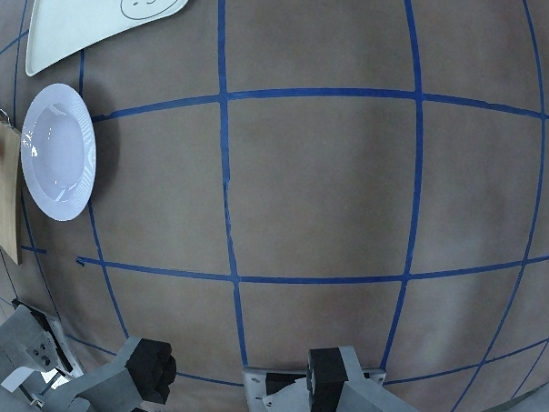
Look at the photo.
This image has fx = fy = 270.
**Camera distance of the point at 491,246 (cm)? Number only.**
30.3

**How far does the camera sit from the point at 95,346 (cm)? Number only.**
46.8

**Let me know the depth of the white tray located at 91,12. In cm, please. Number only.**
27.4

**depth from camera for the white round plate located at 57,119
In cm, please. Number only.**
32.4

**The point at 384,384 — depth (cm)? Number only.**
39.1

